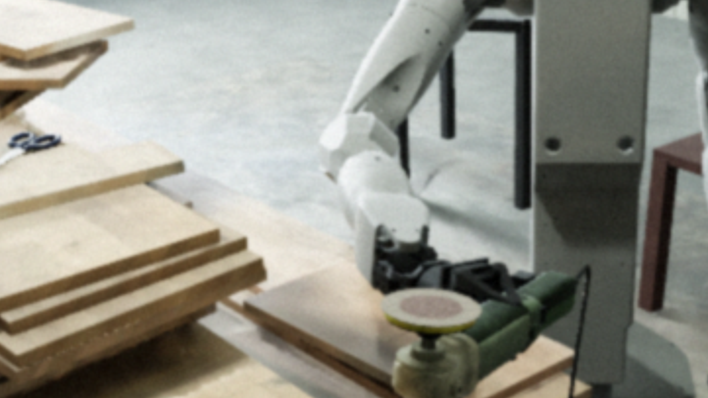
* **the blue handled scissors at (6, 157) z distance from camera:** 1.81 m
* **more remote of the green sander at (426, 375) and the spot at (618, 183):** the spot at (618, 183)
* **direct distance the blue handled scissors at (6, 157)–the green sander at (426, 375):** 0.79 m
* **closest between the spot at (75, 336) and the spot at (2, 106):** the spot at (75, 336)
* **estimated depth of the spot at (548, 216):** 2.33 m
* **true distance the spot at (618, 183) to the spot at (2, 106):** 1.03 m
